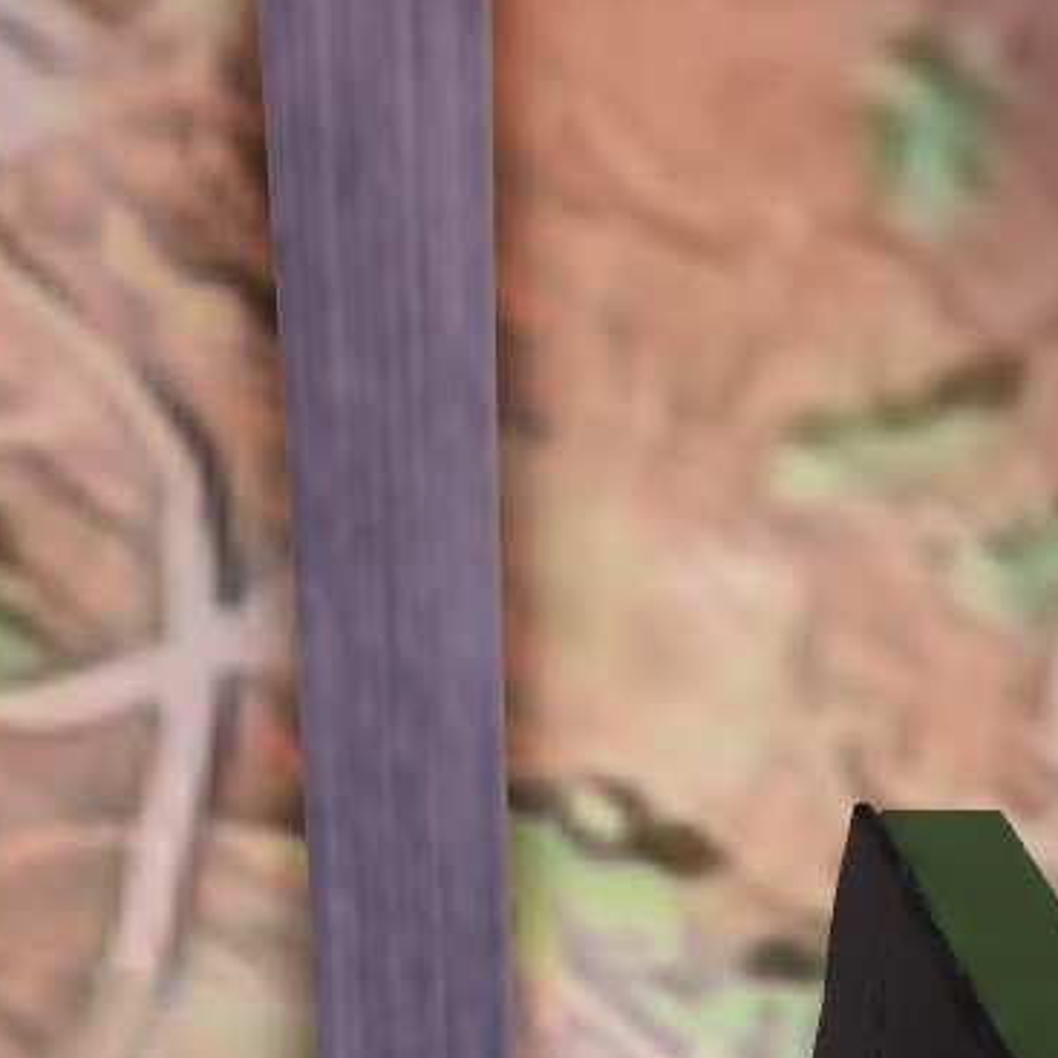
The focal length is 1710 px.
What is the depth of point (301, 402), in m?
0.202
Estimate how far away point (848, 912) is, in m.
0.095
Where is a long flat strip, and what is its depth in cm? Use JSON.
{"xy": [384, 554], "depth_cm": 20.8}
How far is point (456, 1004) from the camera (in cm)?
22.8
